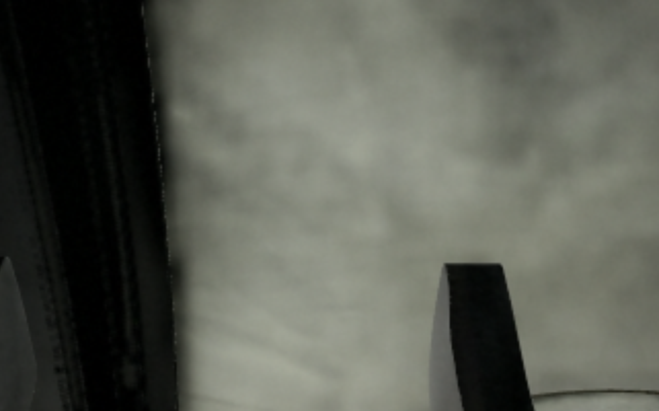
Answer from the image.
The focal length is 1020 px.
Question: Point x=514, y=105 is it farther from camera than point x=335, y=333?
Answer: No.

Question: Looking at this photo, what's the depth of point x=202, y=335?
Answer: About 173 mm.

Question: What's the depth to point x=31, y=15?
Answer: About 126 mm.

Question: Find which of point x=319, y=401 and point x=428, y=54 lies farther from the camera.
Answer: Point x=319, y=401.

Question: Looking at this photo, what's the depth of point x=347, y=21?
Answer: About 132 mm.

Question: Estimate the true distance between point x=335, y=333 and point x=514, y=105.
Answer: About 53 mm.

